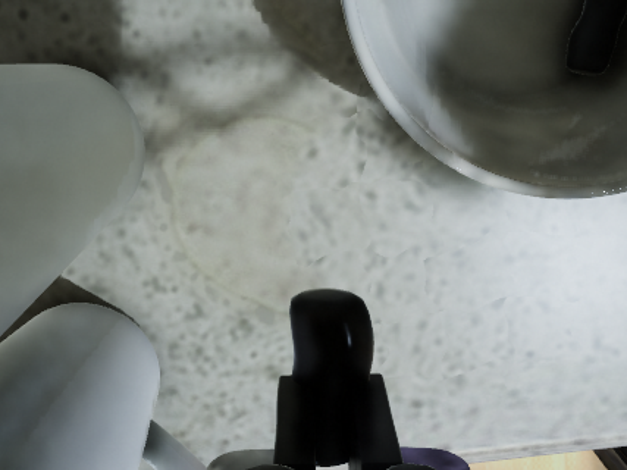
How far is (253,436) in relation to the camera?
351 millimetres

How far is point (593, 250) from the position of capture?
0.330 m

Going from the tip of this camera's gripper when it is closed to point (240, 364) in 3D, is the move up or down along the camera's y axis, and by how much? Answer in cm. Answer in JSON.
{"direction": "down", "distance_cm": 2.2}

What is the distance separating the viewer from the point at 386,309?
33.5cm

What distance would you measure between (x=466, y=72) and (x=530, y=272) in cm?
9.9

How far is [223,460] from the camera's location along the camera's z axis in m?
0.124

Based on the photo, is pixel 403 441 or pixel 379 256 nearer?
pixel 379 256

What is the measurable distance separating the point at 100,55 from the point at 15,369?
138mm

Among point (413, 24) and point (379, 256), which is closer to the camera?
point (413, 24)

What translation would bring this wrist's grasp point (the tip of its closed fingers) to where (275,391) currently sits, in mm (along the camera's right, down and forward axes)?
(-22, 36, 189)

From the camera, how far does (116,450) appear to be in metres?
0.244

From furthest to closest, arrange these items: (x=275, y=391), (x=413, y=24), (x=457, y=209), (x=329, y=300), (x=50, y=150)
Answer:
(x=275, y=391) > (x=457, y=209) > (x=413, y=24) > (x=50, y=150) > (x=329, y=300)

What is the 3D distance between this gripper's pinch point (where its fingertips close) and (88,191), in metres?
0.110

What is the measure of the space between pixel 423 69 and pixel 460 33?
24mm

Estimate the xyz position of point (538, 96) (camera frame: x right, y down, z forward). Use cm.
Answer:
(9.5, -5.9, 30.0)

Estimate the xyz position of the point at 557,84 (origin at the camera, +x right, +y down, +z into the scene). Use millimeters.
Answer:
(103, -64, 301)

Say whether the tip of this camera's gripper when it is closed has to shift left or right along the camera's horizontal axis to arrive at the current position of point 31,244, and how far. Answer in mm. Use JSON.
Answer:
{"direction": "left", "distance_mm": 71}

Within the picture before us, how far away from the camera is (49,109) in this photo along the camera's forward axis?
20.9cm

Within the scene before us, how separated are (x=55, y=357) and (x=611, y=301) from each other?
249 millimetres

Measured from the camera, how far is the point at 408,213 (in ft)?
1.062

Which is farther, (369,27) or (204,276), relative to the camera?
(204,276)

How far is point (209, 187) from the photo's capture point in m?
0.319

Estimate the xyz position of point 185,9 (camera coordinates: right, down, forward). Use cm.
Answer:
(-5.4, -9.6, 29.9)

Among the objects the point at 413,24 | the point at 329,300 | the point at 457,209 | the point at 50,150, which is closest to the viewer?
the point at 329,300

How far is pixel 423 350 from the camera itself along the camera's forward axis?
1.118 ft

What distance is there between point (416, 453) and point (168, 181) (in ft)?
0.716

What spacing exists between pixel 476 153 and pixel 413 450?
5.97 inches
